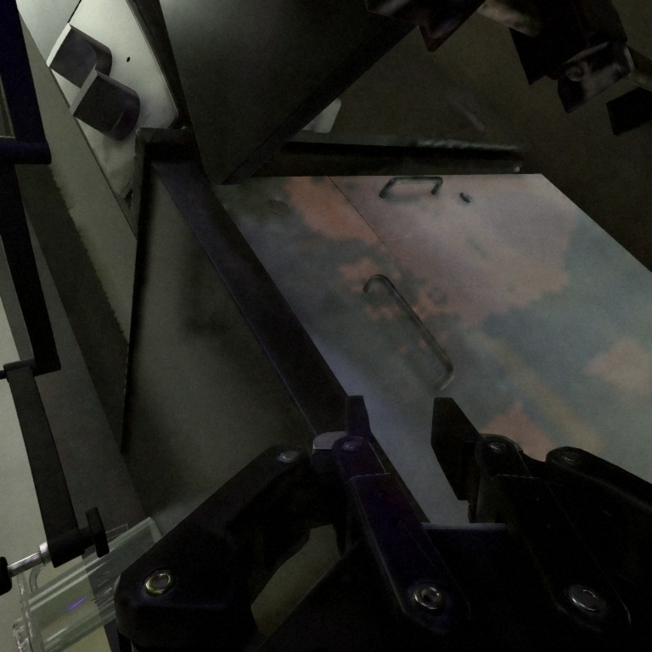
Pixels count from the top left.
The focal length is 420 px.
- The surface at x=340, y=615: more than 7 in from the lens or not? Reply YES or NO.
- NO
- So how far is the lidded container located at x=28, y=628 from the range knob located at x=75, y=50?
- 25.8 in
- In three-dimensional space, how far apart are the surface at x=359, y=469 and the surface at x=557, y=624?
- 2.1 in
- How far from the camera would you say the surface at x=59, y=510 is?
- 13.5 in
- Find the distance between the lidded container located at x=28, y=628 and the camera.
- 20.2 in
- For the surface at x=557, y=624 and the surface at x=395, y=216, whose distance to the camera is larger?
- the surface at x=395, y=216
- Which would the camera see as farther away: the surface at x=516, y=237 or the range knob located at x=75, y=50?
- the surface at x=516, y=237
